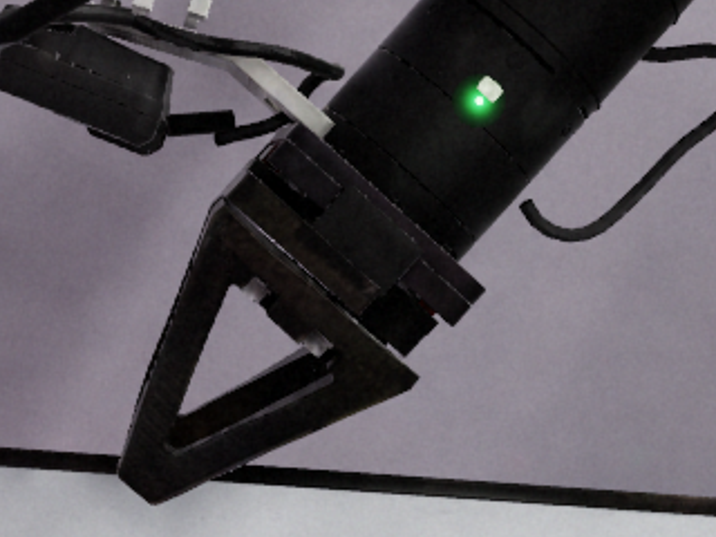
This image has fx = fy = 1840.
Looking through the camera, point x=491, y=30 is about 495 millimetres away.
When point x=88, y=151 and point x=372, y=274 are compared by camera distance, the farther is point x=88, y=151.
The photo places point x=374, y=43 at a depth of 680 millimetres.
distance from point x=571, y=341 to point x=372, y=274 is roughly 342 millimetres
